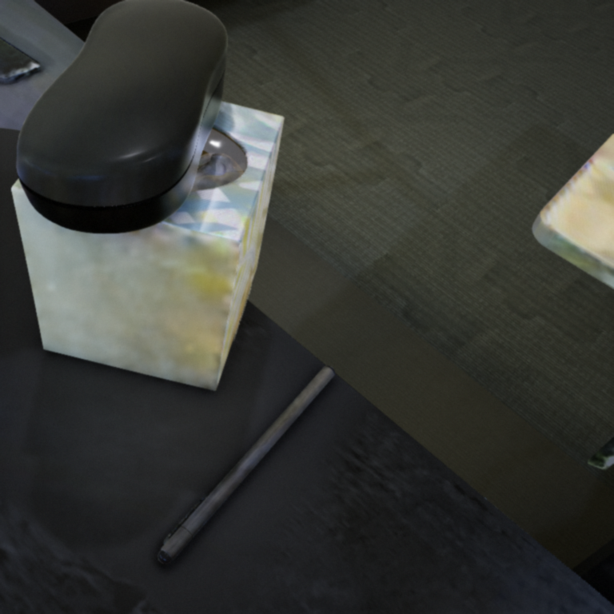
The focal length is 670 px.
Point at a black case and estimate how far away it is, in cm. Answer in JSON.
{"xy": [96, 165], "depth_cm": 27.4}
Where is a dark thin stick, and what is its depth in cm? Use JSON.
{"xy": [185, 532], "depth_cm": 34.5}
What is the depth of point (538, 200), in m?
1.85
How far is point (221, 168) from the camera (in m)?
0.36
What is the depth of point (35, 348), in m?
0.41
